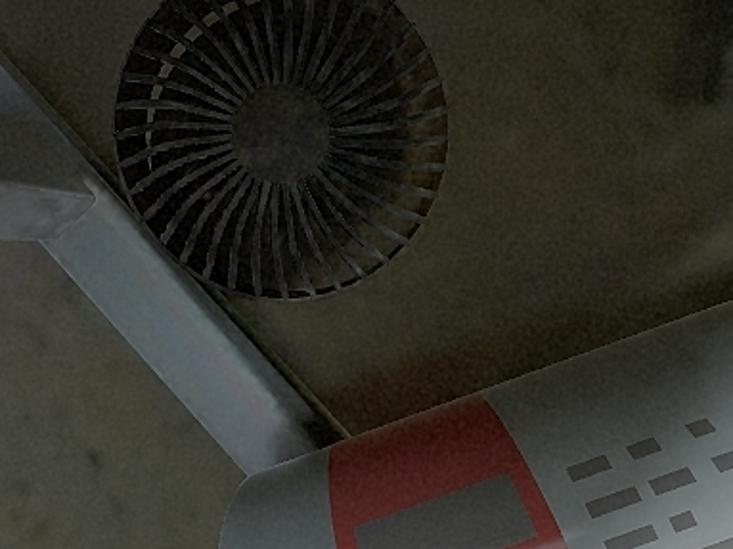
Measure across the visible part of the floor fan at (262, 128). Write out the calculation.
True size ≈ 20.9 cm
Opposite edges: (111, 128), (453, 128)
Size in the image = 453 - 111 = 342 px
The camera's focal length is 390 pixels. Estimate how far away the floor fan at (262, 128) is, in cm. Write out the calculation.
Distance from the camera = focal length · true size / size in the image = 390 · 20.9 / 342 = 23.8 cm
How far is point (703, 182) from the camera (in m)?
0.287
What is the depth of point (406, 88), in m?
0.249
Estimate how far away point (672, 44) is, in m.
0.287
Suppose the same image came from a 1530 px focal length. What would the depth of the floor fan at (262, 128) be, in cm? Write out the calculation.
Distance from the camera = focal length · true size / size in the image = 1530 · 20.9 / 342 = 93.5 cm
